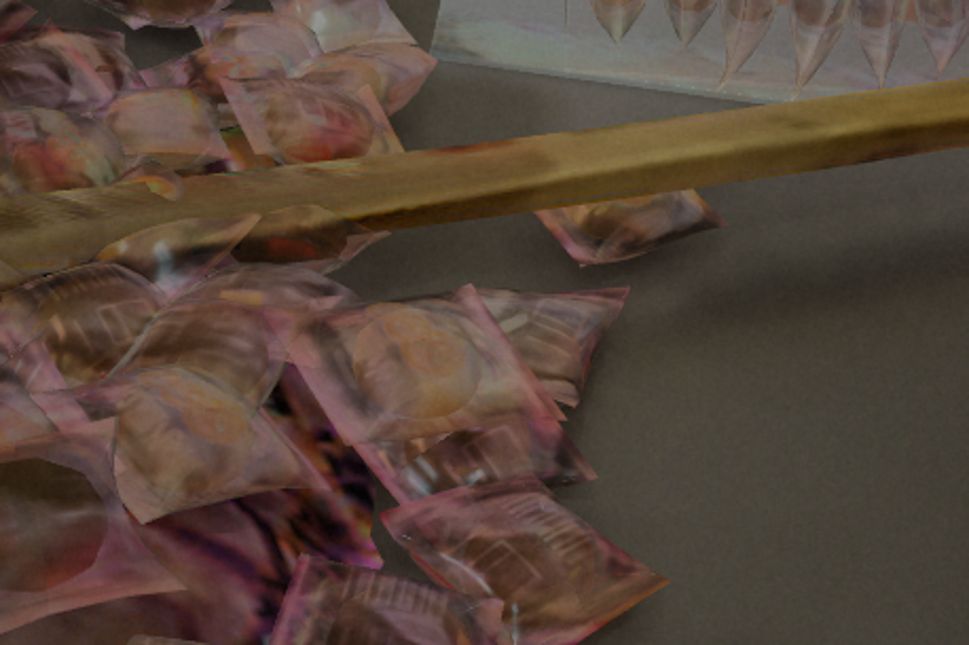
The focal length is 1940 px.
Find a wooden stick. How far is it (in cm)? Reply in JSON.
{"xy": [30, 235], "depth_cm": 79.9}
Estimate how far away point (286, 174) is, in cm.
84.1
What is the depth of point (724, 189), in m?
0.971
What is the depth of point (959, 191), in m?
0.979
